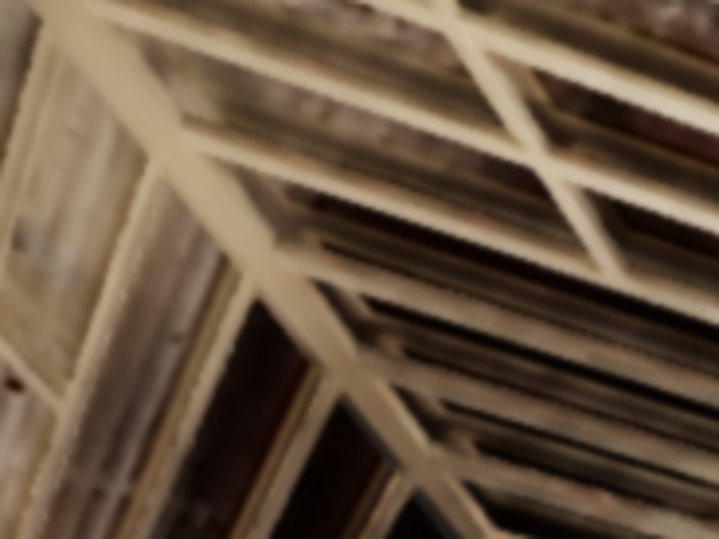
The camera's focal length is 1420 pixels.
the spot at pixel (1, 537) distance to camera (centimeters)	16.3
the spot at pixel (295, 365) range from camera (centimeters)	14.8
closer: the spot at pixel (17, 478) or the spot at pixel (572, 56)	spot at pixel (572, 56)
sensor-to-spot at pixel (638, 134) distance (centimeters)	13.2
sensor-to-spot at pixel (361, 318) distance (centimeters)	14.5
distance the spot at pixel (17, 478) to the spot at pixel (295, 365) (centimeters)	3.5
